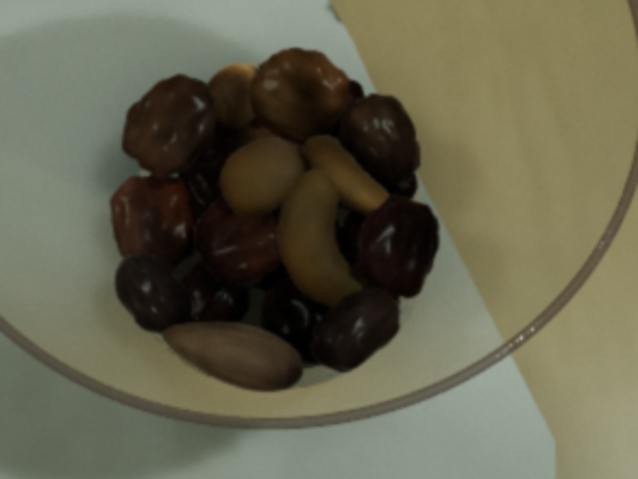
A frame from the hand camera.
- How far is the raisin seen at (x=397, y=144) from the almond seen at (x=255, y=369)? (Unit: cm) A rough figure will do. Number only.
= 4
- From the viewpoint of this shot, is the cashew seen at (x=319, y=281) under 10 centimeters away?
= Nope.
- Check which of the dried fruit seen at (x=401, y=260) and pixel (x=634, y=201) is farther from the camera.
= pixel (x=634, y=201)
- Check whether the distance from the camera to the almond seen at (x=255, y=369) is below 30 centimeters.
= Yep.
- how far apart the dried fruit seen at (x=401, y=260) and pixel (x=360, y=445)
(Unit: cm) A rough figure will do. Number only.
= 3
